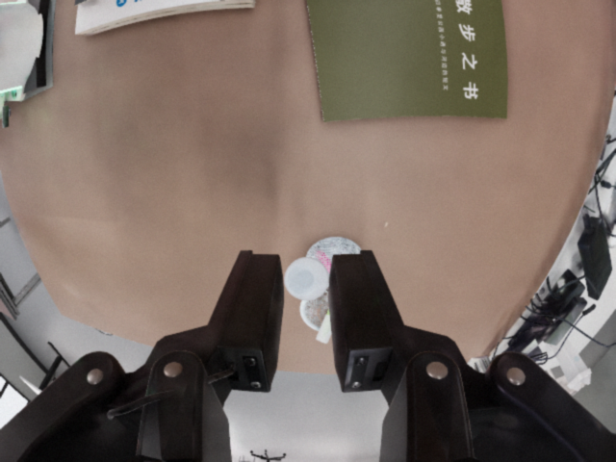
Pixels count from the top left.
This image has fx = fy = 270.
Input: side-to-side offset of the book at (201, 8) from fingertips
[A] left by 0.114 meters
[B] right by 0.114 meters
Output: [A]
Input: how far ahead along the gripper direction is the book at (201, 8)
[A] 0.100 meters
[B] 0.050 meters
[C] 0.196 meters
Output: [C]
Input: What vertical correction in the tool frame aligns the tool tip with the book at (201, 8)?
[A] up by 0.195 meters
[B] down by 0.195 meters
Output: [A]
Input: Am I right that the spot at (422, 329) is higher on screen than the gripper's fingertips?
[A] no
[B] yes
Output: [A]
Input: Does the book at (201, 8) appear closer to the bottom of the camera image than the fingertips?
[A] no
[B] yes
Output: [A]
